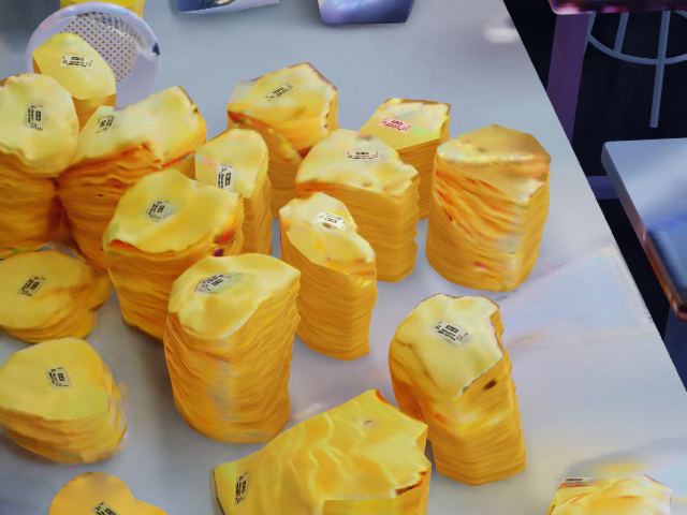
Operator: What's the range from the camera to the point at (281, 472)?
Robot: 334 cm from the camera.
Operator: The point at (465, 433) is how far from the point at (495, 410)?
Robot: Straight line: 6 cm.
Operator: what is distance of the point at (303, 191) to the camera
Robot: Estimated at 380 cm.
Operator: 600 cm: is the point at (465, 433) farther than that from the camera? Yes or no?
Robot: no
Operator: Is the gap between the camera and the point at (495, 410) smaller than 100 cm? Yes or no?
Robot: no
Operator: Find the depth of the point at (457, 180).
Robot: Its depth is about 379 cm.
